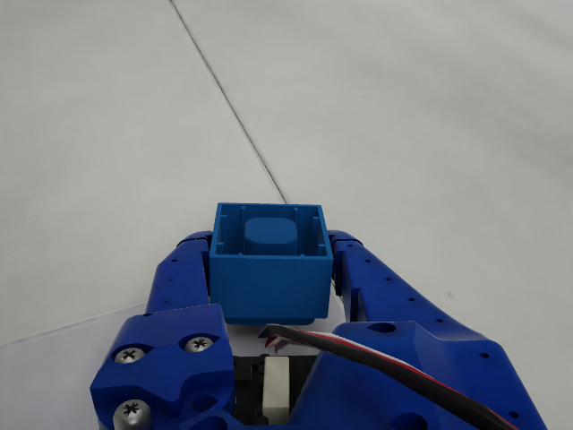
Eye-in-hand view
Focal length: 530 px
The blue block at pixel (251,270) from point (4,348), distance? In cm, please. Approx. 8.4 cm.
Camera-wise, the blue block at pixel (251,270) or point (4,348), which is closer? The blue block at pixel (251,270).
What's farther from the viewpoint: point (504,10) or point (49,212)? Point (504,10).
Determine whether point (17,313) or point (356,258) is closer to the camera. Point (356,258).
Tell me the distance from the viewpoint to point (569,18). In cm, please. Approx. 34.2 cm.
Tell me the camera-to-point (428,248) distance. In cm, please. Approx. 19.8 cm.
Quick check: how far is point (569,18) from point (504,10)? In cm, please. Approx. 4.1 cm.
